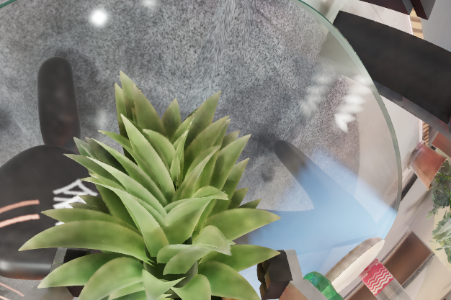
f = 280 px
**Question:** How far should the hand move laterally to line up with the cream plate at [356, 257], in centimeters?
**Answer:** Maybe 29.9 centimeters to the right.

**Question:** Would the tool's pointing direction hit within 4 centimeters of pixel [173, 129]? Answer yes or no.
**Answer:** No.

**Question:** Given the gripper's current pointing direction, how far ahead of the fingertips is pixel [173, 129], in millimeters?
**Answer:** Estimated 7 millimeters.

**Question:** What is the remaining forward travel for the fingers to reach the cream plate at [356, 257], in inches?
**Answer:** Approximately 5.8 inches.

